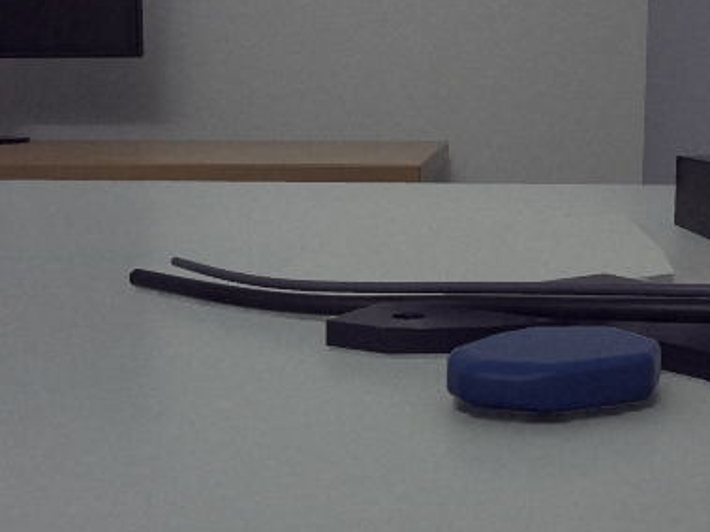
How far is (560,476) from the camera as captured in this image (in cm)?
14.8

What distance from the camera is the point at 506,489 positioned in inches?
5.63

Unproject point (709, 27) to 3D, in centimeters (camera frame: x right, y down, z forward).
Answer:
(42.2, -28.4, 126.7)

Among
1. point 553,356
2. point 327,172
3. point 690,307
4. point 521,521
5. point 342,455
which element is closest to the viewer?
point 521,521

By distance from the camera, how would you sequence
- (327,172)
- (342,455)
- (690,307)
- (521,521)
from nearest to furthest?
(521,521), (342,455), (690,307), (327,172)

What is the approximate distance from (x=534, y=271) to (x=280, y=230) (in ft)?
0.517

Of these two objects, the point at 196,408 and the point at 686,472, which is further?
the point at 196,408

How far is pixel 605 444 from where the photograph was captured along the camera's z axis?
0.162 metres

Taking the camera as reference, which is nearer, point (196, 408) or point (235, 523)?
point (235, 523)

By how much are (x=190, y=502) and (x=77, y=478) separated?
0.019 meters

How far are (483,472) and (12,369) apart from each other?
10.5cm

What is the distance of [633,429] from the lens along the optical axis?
0.554 feet

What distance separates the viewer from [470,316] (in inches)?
9.03

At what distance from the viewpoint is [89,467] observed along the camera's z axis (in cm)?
15.3

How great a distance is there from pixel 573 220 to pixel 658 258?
114 millimetres

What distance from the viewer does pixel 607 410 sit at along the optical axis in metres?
0.179

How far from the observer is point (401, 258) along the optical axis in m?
0.340

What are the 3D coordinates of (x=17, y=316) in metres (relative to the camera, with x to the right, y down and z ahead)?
(-0.082, 0.012, 0.263)

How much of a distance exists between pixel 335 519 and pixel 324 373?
0.074 m

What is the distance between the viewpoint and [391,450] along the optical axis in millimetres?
160

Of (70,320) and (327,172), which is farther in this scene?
(327,172)

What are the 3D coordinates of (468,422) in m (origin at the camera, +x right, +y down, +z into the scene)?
(0.018, 0.025, 0.174)

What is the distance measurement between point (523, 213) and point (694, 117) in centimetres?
92.4
